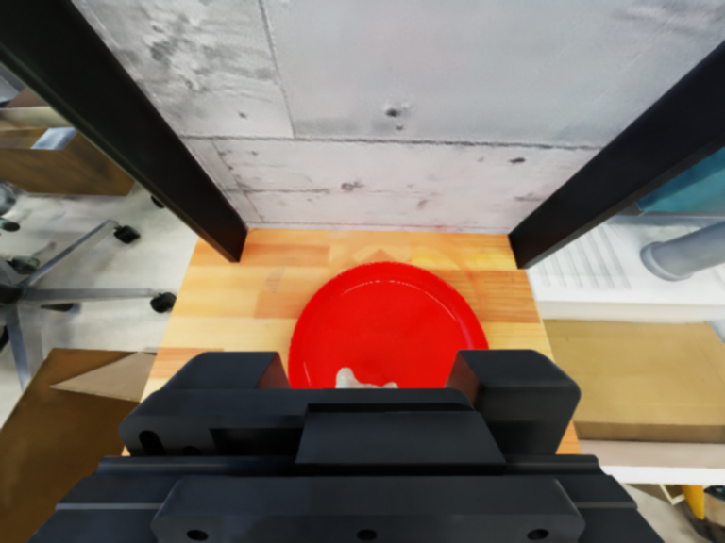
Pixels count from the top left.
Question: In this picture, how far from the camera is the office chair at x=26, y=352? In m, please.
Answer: 0.636 meters

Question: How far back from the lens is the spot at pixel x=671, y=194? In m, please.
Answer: 0.205 meters

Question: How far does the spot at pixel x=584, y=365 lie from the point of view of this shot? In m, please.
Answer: 0.302 meters

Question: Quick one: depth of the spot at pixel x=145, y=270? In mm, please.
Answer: 886 millimeters

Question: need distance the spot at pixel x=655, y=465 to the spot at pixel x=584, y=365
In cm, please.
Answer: 12.0 centimeters

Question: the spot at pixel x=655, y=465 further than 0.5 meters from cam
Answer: no

